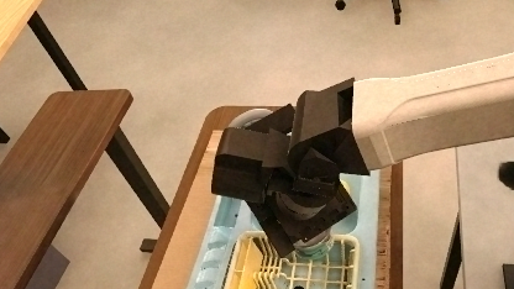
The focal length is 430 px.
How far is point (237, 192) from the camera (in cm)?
41.9
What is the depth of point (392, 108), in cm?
33.6
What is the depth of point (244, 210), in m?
0.693
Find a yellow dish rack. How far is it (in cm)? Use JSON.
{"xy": [246, 285], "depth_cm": 61.9}
